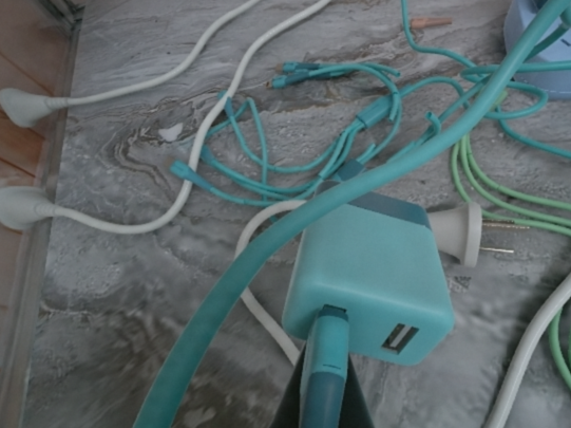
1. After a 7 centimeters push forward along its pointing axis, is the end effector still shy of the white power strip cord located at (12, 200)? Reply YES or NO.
YES
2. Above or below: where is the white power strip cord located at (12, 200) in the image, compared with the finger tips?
above
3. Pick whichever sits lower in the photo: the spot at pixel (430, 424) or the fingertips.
the spot at pixel (430, 424)
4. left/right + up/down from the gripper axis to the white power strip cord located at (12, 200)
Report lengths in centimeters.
23.2 centimeters to the left, then 1.5 centimeters down
